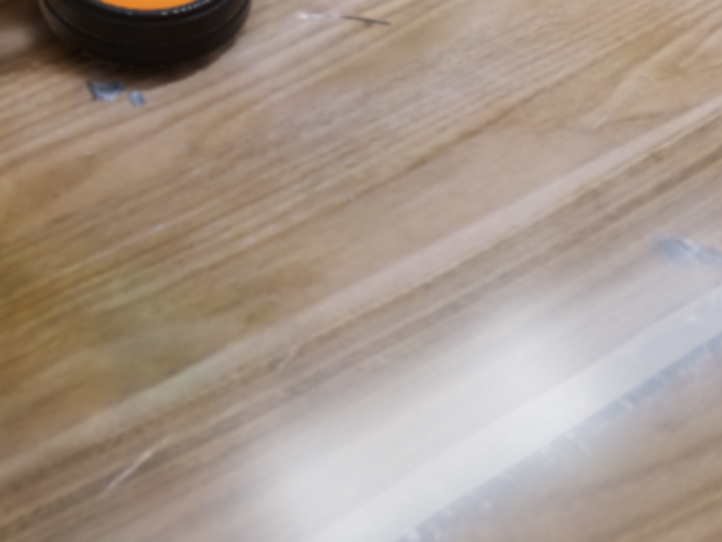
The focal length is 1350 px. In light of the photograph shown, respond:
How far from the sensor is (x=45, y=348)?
475 millimetres

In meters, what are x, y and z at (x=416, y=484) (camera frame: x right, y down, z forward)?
(0.019, 0.072, 0.461)

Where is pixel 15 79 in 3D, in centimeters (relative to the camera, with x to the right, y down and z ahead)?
(-13.8, -7.7, 54.2)

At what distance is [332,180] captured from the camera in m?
0.530

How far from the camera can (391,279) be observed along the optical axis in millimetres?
507

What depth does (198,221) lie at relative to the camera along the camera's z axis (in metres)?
0.512

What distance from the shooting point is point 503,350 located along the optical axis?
19.48 inches

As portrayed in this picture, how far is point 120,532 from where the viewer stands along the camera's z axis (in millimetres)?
441

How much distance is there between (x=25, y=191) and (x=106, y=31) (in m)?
0.073

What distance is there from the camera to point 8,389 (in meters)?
0.465

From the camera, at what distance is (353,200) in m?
0.526

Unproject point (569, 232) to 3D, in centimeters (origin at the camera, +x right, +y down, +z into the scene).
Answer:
(8.2, -1.5, 52.8)

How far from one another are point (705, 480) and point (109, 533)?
8.02 inches

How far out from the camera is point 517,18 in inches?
23.31

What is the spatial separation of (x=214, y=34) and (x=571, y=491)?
23.1cm

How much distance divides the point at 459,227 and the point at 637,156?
8.7 cm

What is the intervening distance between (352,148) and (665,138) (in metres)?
0.133
